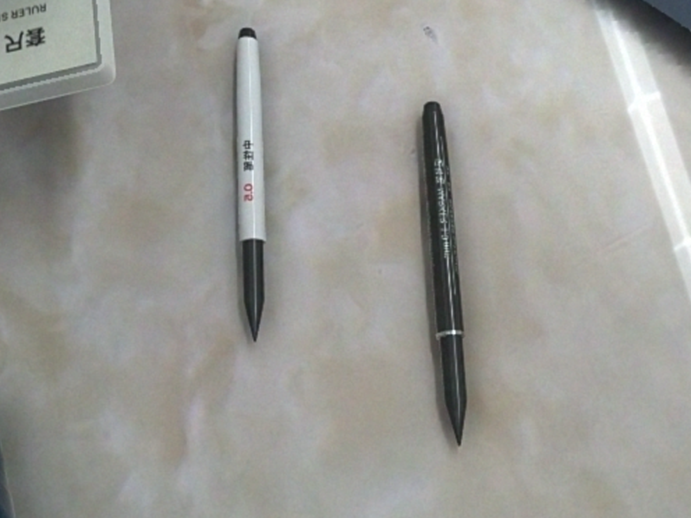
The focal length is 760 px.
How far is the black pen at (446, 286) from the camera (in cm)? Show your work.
Real size ≈ 13.7 cm
Opposite edges: (432, 100), (459, 446)
Size in the image = √((459 - 432)² + (446 - 100)²) = 347 px
Distance = focal length · real size / size in the image = 760 · 13.7 / 347 = 30.0 cm
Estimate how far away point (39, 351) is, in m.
0.292
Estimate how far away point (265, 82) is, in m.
0.326
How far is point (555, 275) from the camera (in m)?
0.296
